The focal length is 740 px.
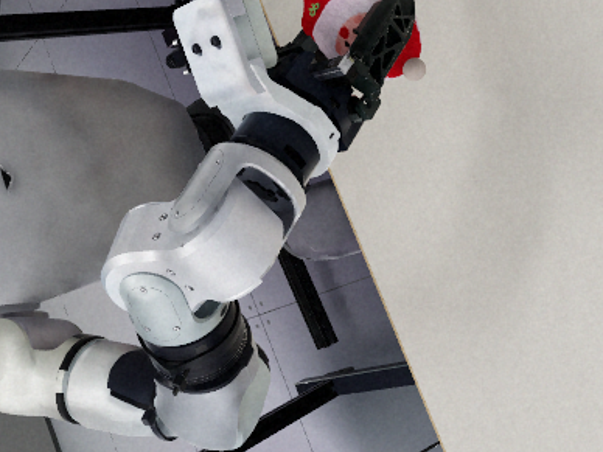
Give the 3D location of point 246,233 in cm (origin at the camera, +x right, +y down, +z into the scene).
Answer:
(-2.8, 0.4, 36.6)

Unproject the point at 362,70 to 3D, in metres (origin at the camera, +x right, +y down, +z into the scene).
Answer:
(0.033, -0.084, 0.395)

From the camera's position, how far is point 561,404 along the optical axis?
1.894ft

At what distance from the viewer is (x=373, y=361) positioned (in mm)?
1819

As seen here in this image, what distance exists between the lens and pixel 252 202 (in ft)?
1.229

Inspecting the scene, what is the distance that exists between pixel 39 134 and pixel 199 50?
0.273m

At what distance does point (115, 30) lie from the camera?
165.5cm

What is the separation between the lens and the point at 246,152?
1.230 feet

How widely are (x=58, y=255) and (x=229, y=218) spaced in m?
0.297

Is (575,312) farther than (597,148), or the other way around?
(575,312)

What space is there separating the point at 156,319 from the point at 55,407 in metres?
0.201

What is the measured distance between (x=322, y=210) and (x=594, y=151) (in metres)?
0.396

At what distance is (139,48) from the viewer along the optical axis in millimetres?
2197

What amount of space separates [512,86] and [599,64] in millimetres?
65

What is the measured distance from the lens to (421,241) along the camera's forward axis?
2.077 feet

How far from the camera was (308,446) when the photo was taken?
81.97 inches

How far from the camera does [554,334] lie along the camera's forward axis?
56.7 centimetres

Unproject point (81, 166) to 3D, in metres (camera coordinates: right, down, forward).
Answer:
(-0.190, -0.051, 0.629)
